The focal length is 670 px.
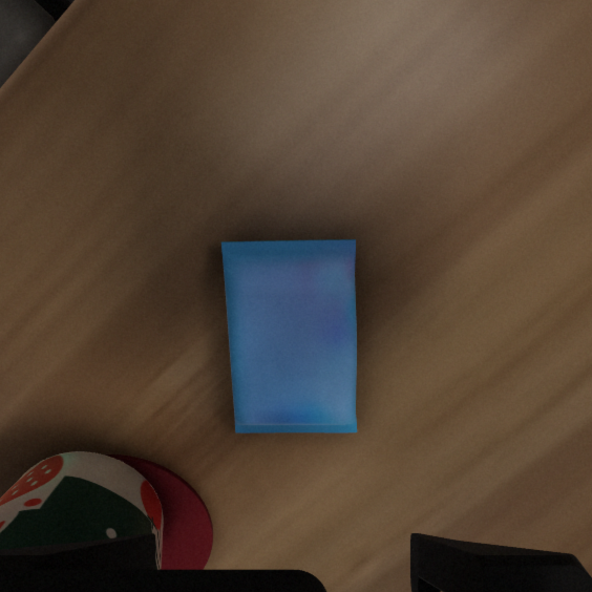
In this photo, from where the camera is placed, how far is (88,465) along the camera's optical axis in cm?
30.0

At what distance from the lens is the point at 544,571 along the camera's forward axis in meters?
0.122

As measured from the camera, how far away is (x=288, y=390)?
0.276 m

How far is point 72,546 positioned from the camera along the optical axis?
15.1cm

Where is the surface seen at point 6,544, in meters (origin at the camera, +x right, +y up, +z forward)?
(-0.102, -0.086, 0.253)

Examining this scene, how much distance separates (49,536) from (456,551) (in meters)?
0.170

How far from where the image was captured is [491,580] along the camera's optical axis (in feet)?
0.401

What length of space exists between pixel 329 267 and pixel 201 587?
0.152 metres

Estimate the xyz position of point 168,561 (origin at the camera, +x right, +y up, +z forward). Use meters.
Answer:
(-0.060, -0.125, 0.340)

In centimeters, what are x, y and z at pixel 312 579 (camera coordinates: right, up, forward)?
(0.3, -4.8, 12.0)

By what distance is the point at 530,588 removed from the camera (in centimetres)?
12.2

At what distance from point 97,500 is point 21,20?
639 mm

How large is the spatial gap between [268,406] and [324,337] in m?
0.039

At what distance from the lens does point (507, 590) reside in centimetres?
12.2

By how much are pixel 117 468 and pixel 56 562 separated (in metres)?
0.176

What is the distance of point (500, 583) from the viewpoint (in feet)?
0.401

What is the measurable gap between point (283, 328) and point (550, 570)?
15.5 centimetres

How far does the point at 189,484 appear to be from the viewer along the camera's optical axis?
322 mm
